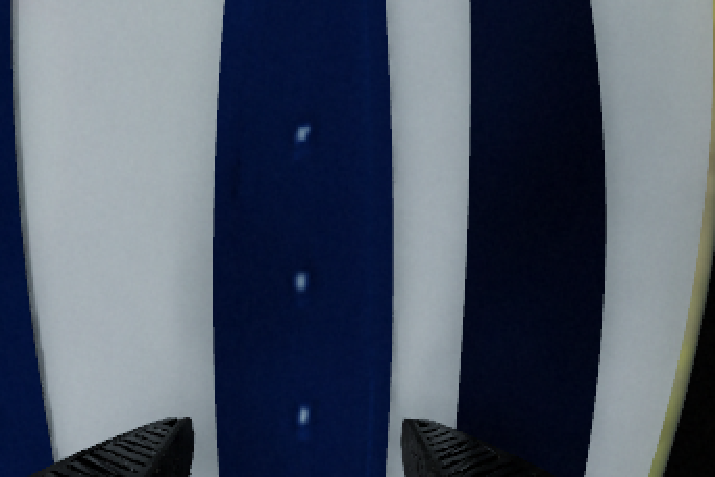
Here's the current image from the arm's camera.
Prompt: Please report the distance between the fingertips and the blue strap at (301, 63).
Response: 8.9 cm

Prompt: How far left or right should I steer the arm to line up with point (422, 403)?
Response: right by 3.3 cm

Prompt: How far away along the pointing direction is point (422, 403) from the gripper fingertips?
Response: 1.0 cm

